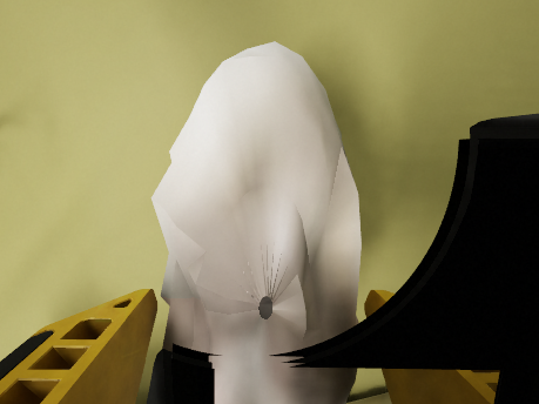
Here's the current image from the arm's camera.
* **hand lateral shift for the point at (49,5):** Left 5.7in
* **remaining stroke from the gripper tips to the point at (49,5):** 6.2in
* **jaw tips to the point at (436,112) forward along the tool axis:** 5.3in
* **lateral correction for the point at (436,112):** Right
